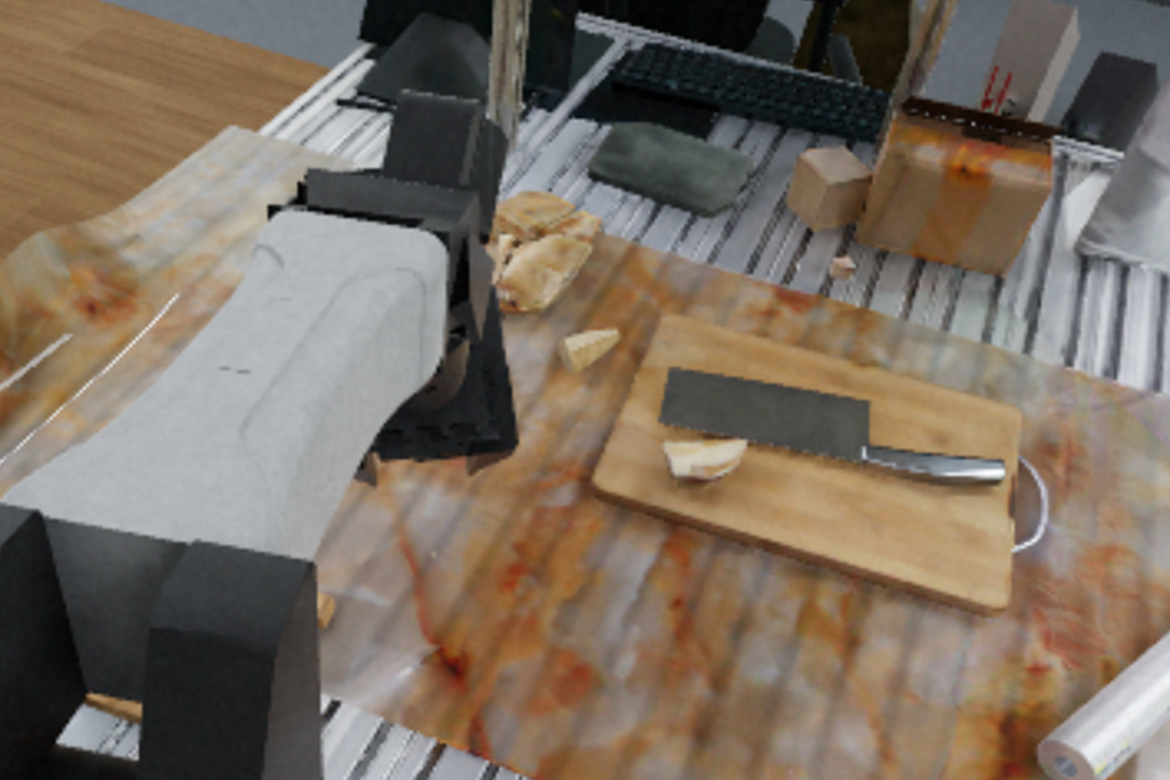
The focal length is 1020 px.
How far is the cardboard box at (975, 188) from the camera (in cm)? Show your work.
Actual span ≈ 16.3 cm
Edge pixels: (876, 165), (1044, 205)
Span in the image = √((1044 − 876)² + (205 − 165)²) = 173 px
Depth = focal length × actual span / span in the image = 1020 × 16.3 / 173 = 96.1 cm
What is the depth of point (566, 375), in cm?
93.4
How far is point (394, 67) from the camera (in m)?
1.221
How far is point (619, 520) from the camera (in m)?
0.828
